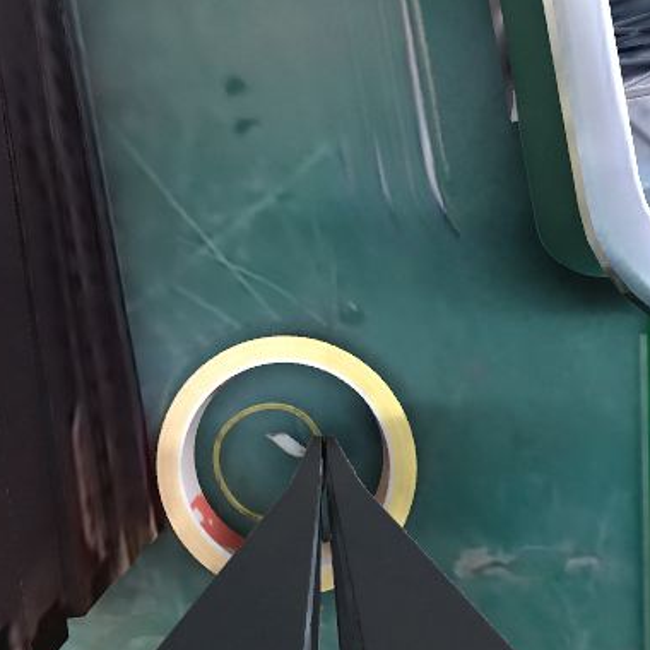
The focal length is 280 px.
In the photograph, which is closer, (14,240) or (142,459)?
(14,240)

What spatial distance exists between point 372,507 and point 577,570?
11.5 cm

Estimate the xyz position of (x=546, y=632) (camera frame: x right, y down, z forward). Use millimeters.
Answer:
(85, 121, 107)

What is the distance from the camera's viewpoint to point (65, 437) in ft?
0.247

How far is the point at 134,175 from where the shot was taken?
11.2 cm

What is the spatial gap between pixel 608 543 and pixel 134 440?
18.6 centimetres

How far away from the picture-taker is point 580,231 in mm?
89

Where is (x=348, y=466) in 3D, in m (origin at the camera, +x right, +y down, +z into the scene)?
(0.006, 0.041, 0.077)

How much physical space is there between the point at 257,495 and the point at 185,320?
0.076 meters

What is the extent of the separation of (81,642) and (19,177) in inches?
6.94

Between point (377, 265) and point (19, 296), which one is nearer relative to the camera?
point (19, 296)

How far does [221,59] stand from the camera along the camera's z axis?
116 mm

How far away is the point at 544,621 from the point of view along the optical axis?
107mm

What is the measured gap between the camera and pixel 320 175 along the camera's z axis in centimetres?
11.4

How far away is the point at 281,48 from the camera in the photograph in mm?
117

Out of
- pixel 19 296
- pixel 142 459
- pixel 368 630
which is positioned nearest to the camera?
pixel 368 630

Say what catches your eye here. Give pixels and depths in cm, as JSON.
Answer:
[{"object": "yellow tape roll", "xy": [397, 445], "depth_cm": 9.8}, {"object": "metal tray", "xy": [630, 194], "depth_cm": 6.5}, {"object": "dark brown board", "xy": [43, 308], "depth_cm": 7.7}]

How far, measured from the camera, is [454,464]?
4.31 inches
